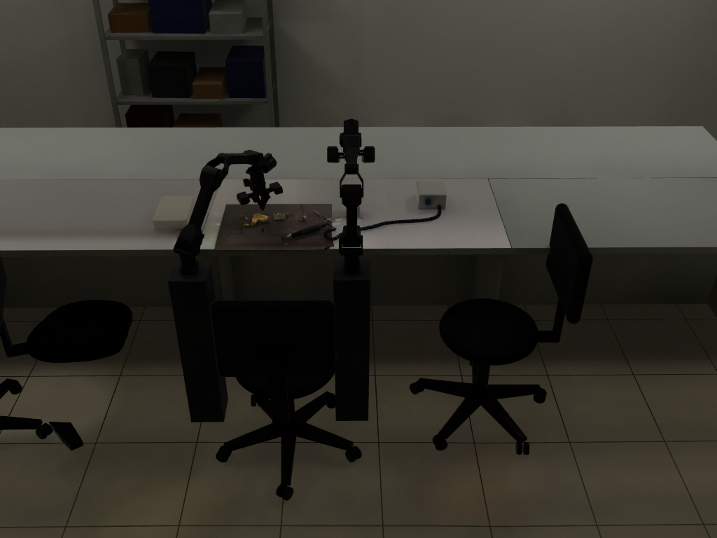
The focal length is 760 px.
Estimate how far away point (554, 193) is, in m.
3.44
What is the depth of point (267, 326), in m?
2.45
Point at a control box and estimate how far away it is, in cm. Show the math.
Location: (437, 196)
Endpoints: (415, 194), (446, 194)
Size in the image = 446 − 415 = 31 px
True size ≈ 14.0 cm
Depth = focal length × true size / size in the image = 760 × 14.0 / 31 = 343.2 cm
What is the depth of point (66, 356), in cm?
289.2
